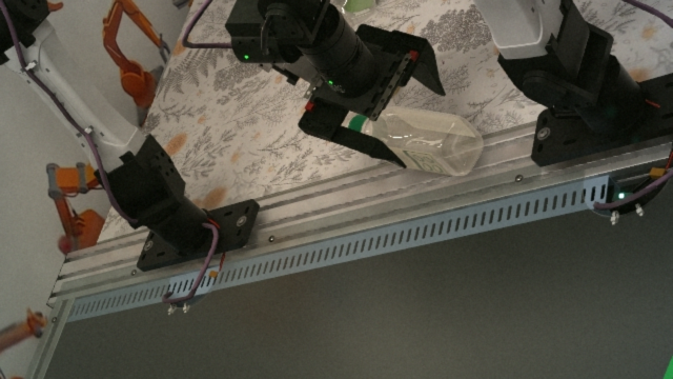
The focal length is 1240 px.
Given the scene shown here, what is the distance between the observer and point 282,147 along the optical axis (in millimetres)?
1644

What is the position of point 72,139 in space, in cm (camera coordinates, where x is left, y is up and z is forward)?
(40.7, 7.7, 190.2)

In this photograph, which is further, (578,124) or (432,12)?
(432,12)

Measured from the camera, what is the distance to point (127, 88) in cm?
201.4

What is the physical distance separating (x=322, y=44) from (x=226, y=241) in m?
0.385

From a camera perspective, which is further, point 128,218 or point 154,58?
point 154,58

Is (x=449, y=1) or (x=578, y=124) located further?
(x=449, y=1)

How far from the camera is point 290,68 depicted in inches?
54.57

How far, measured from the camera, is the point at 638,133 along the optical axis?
3.955 feet

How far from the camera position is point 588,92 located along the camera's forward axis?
116.8 centimetres

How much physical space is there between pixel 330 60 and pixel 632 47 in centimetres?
32.7

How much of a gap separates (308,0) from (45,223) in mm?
791

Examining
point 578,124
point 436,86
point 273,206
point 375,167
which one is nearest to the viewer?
point 578,124

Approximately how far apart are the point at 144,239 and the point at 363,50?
0.574 metres

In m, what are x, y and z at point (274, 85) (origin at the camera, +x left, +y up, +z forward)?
(0.087, 0.147, 1.748)

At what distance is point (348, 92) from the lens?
133.2 centimetres

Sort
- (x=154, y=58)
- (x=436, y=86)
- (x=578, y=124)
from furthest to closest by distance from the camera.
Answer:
1. (x=154, y=58)
2. (x=436, y=86)
3. (x=578, y=124)

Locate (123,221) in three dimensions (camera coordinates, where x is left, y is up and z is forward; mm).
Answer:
(310, -47, 1798)

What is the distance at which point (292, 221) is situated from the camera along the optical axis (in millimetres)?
1536

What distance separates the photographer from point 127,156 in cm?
151.8

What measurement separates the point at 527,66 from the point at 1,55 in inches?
25.94

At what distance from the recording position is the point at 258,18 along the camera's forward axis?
1.281 metres

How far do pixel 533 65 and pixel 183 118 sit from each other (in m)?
0.814
